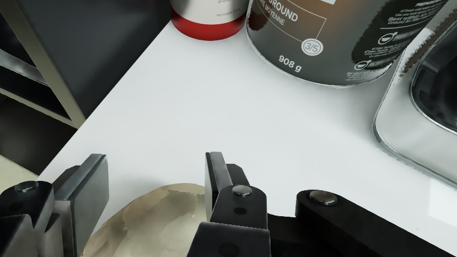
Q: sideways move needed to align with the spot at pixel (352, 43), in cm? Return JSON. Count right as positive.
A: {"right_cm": 14.5}
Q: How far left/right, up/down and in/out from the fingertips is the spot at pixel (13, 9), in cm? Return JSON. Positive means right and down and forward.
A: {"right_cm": -9.6, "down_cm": -8.0, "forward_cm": 7.1}
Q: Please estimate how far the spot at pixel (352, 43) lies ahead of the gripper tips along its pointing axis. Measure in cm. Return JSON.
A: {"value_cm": 11.9}
